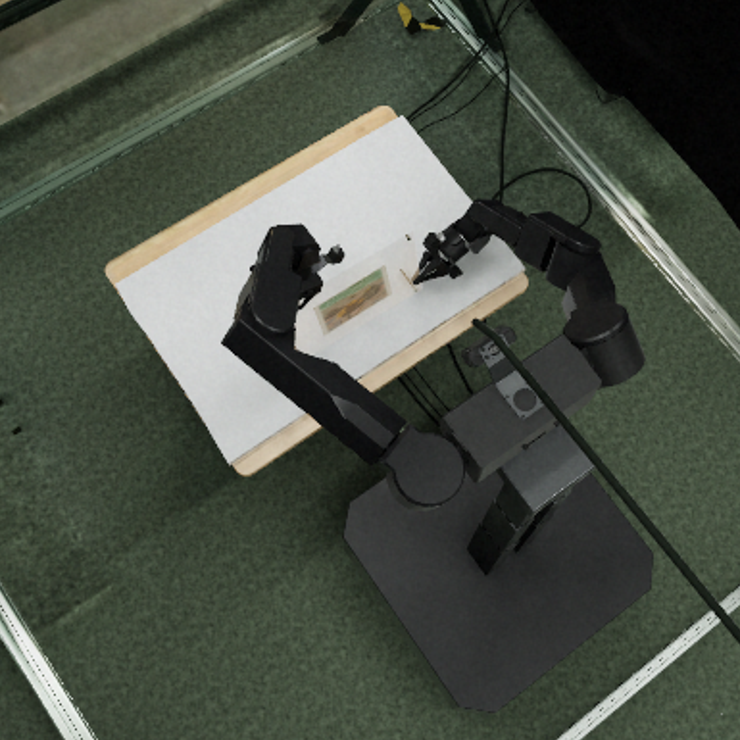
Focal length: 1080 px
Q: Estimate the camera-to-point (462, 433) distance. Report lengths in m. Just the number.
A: 1.80
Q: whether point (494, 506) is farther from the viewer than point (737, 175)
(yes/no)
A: No
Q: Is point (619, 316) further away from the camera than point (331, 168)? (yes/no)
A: No
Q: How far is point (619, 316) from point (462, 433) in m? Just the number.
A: 0.35
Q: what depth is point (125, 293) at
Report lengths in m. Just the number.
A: 2.49
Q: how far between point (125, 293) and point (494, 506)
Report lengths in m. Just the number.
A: 0.98
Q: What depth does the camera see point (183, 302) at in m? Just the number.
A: 2.49
